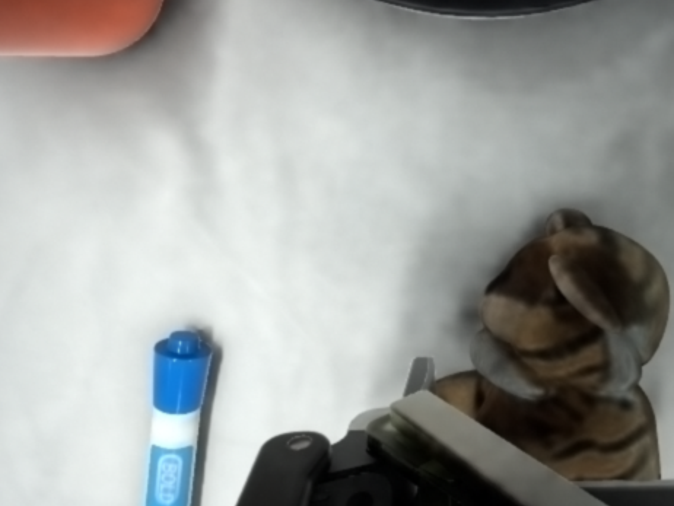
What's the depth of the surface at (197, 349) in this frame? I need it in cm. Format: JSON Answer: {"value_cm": 21.3}
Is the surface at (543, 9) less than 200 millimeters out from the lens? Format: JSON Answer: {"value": true}
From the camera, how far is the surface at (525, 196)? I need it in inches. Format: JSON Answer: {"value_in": 7.2}
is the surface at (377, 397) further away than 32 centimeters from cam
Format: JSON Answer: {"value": false}
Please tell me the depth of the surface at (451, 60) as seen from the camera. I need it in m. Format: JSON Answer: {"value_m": 0.181}
